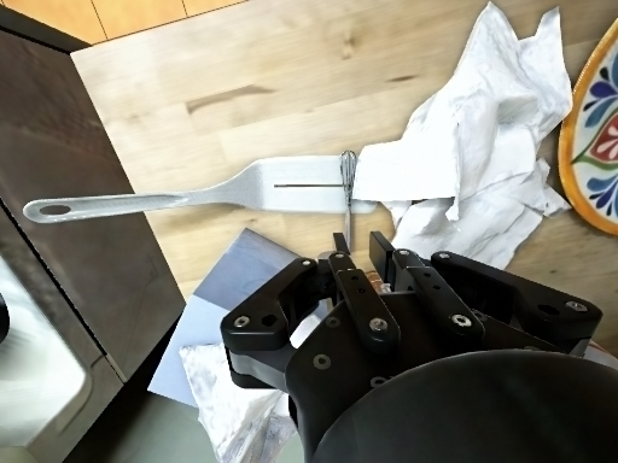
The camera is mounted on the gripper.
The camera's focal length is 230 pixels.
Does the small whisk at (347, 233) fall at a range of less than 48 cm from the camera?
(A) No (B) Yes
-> (B)
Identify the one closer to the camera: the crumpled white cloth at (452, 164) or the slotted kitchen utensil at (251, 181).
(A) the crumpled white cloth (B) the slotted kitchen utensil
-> (A)
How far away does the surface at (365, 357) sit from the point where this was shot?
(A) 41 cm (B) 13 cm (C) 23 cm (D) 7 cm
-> (D)
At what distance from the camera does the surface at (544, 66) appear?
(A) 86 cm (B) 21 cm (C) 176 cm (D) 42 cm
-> (B)
